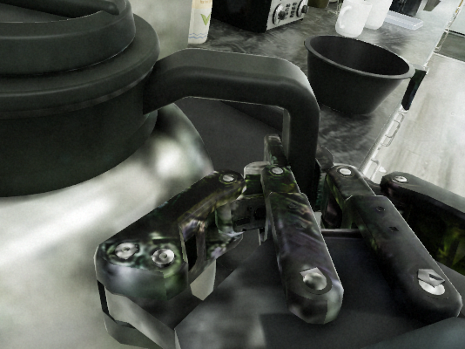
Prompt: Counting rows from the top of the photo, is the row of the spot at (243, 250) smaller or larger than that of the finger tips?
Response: Larger

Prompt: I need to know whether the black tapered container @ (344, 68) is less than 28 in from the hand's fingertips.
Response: Yes

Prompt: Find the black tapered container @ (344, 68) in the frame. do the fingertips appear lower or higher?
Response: Lower

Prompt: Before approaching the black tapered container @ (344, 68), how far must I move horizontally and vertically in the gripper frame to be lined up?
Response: 5.4 in right; 0.9 in down

